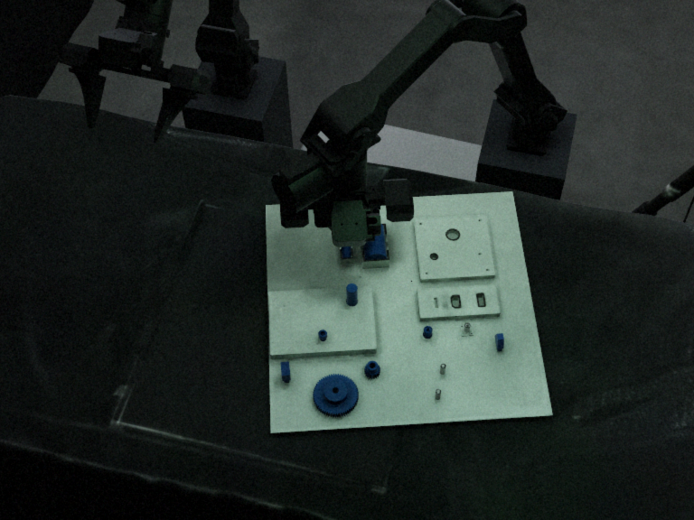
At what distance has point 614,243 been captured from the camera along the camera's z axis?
1654 mm

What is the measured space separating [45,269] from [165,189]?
223 mm

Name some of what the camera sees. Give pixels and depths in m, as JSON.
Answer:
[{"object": "large blue gear", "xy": [333, 391], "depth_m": 1.505}]

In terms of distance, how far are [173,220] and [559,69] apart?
4.918ft

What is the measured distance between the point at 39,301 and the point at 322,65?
144.8 centimetres

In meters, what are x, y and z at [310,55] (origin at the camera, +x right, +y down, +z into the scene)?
(-0.097, -0.542, 2.906)

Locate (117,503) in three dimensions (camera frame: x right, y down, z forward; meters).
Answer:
(-0.317, 0.337, 1.523)

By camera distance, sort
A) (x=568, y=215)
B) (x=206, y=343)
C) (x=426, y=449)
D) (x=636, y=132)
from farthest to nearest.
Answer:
(x=636, y=132) > (x=568, y=215) > (x=206, y=343) > (x=426, y=449)

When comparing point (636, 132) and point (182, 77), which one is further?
point (636, 132)

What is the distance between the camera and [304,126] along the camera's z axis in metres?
2.768

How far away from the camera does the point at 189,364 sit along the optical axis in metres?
1.552

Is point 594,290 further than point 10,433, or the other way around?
point 594,290

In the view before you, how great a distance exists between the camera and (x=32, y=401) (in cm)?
152.3

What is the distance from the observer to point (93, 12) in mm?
3006

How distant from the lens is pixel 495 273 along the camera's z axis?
1.621m

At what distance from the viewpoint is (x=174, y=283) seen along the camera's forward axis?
1627 millimetres

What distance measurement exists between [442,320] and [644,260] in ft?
1.069

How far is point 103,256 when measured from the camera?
5.432 feet
